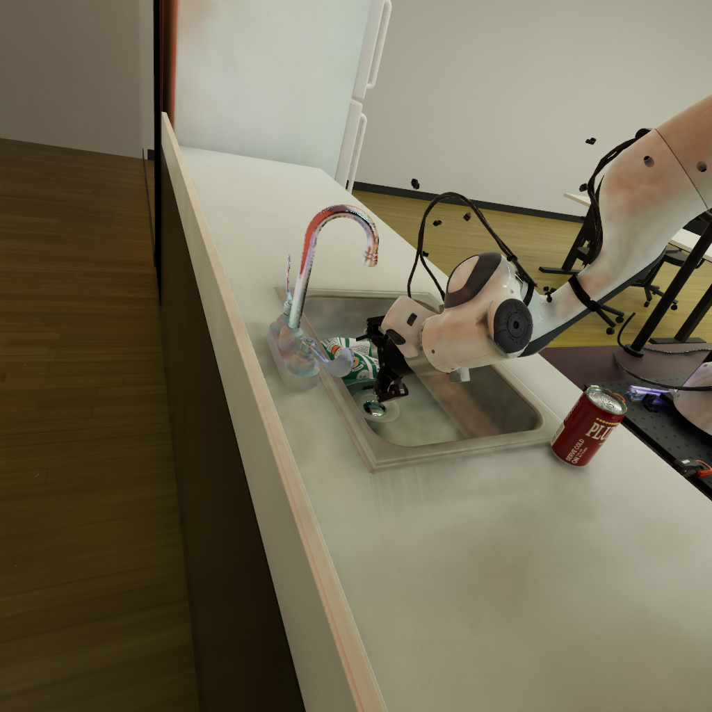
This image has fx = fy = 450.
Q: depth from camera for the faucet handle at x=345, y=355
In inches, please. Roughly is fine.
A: Close to 22in.
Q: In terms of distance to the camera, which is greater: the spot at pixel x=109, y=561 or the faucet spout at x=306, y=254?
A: The spot at pixel x=109, y=561 is more distant.
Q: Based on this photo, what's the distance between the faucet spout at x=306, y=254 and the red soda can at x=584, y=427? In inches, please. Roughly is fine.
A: That's roughly 17in.
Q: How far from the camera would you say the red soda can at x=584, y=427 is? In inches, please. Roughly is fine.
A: It's about 24in away.
